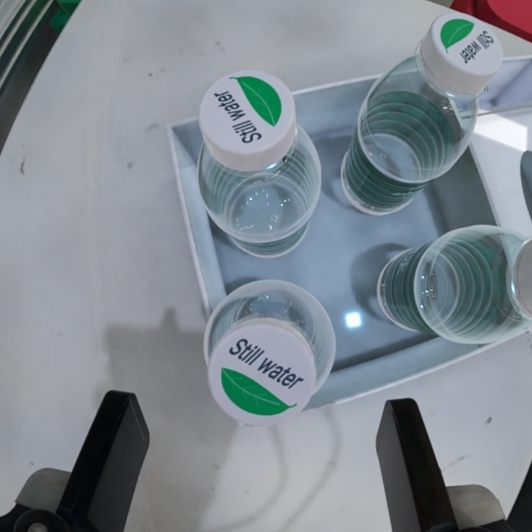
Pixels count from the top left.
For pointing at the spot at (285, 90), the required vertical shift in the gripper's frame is up.
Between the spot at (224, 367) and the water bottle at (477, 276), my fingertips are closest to the spot at (224, 367).
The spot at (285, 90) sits 0.096 m from the gripper's fingertips.
